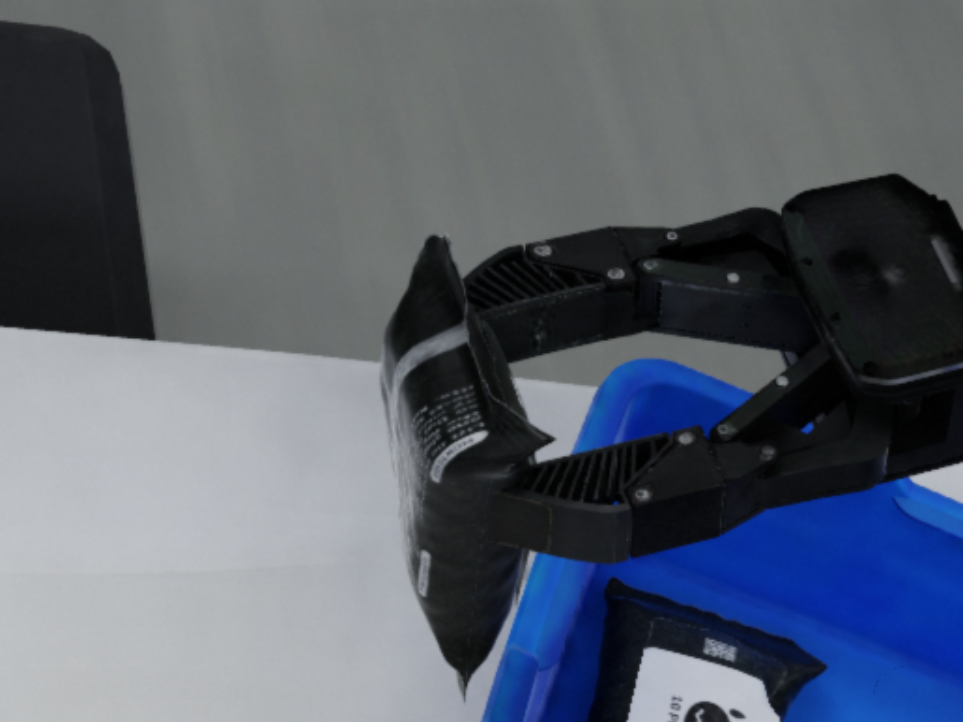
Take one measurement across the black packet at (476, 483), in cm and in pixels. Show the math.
True size: about 12.9 cm
Edges: (443, 236), (497, 635)
Apparent size = sqrt((497 - 443)^2 + (635 - 236)^2) = 403 px
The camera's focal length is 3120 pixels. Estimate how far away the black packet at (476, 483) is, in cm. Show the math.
Distance = focal length * true size / apparent size = 3120 * 12.9 / 403 = 99.9 cm
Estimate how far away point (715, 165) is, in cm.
255.7
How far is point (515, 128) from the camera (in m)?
2.508
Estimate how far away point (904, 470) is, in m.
0.961
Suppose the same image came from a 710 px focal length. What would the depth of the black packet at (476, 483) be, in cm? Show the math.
Distance = focal length * true size / apparent size = 710 * 12.9 / 403 = 22.7 cm
